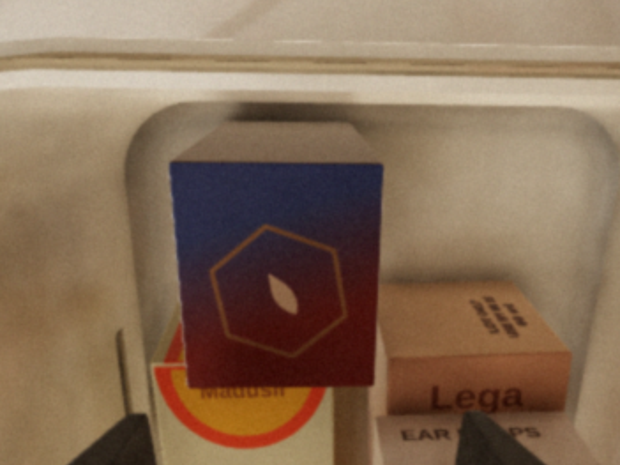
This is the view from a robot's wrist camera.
depth to the blue red small box seen at (239, 213) ... 117 millimetres
the blue red small box seen at (239, 213) width ... 36 millimetres
